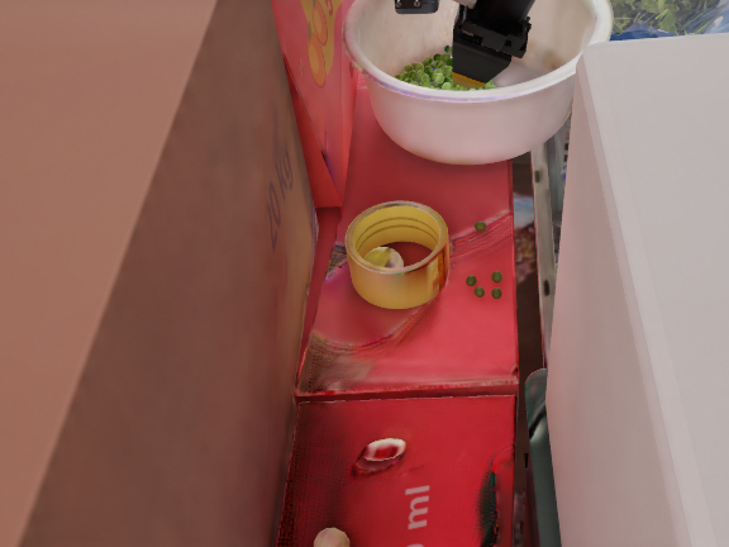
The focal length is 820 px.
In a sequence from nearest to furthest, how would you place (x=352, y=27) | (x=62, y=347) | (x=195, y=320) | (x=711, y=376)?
(x=711, y=376) → (x=62, y=347) → (x=195, y=320) → (x=352, y=27)

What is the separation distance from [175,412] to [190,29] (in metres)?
0.222

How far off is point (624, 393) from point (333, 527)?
353mm

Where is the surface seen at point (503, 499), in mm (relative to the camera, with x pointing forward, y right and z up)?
(603, 101, -165)

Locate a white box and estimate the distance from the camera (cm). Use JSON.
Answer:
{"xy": [599, 514], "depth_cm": 36.9}

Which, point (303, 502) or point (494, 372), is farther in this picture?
point (494, 372)

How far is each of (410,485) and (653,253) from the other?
0.370 meters

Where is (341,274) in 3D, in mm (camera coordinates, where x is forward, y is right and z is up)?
(763, -22, -1)

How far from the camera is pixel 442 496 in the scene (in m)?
0.609

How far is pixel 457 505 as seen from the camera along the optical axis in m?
0.603

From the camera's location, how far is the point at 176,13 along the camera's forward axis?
49.2cm

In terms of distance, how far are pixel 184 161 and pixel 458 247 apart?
0.385m

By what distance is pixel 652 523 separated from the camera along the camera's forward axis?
263 mm

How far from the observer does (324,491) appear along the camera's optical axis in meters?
0.622

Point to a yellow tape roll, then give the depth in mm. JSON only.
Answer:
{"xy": [423, 284], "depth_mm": 710}

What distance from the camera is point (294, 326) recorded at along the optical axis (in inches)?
27.25

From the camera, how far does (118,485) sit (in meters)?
0.344

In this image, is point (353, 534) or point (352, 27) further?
point (352, 27)

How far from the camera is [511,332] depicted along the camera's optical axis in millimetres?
697
